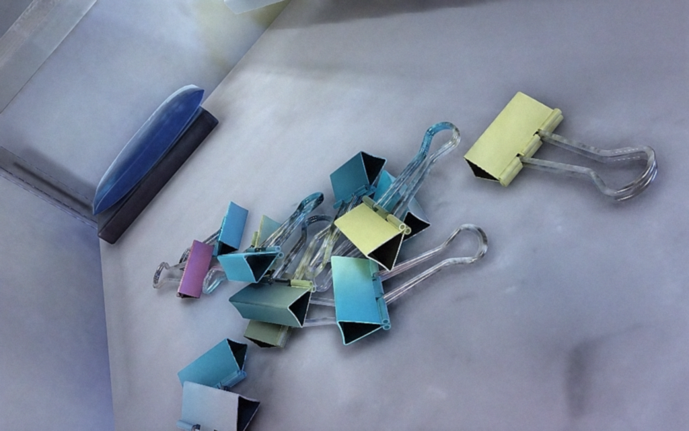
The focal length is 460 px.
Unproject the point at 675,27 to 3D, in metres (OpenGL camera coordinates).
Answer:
(0.092, 0.053, -0.127)

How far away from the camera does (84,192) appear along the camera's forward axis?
425mm

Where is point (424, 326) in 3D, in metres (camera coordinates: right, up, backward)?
(0.022, -0.030, -0.124)

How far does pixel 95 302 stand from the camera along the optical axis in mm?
292

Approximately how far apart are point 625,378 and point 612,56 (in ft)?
0.316

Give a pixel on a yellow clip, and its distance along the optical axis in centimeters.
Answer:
[493,147], 13.4 centimeters

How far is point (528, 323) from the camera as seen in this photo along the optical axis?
105 mm

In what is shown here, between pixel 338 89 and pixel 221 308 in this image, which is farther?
pixel 338 89

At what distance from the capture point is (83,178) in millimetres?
421

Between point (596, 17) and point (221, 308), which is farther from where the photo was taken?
point (221, 308)

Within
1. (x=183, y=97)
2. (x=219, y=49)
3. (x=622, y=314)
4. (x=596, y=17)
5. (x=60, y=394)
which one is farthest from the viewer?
(x=219, y=49)

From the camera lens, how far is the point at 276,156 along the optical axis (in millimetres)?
255

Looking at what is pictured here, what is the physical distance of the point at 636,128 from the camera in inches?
4.60

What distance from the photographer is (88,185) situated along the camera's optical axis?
0.425 meters

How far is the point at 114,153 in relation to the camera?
42.7 cm

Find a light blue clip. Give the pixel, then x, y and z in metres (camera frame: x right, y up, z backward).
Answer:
[354, 275], at (0.003, -0.018, -0.138)

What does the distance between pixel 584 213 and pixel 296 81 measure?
234mm

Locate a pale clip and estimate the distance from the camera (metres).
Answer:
(234, 413), 0.138 metres

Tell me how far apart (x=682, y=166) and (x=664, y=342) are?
1.67 inches

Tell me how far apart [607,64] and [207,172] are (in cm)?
25.2
